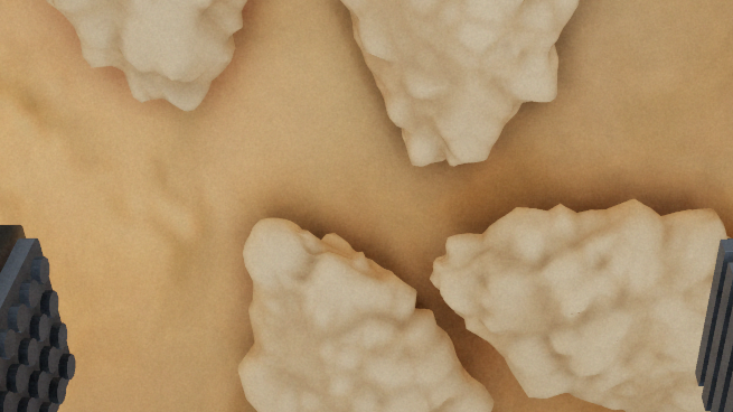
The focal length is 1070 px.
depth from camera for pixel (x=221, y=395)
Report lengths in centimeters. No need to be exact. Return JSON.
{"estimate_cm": 31}
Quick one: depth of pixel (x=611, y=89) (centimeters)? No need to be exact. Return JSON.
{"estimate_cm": 27}
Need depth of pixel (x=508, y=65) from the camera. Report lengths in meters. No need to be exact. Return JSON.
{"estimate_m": 0.24}
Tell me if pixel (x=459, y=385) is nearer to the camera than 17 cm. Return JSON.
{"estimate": false}
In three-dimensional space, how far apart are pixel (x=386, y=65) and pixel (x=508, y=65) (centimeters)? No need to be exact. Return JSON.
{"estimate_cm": 3}
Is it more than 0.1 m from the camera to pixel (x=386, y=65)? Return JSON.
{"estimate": true}
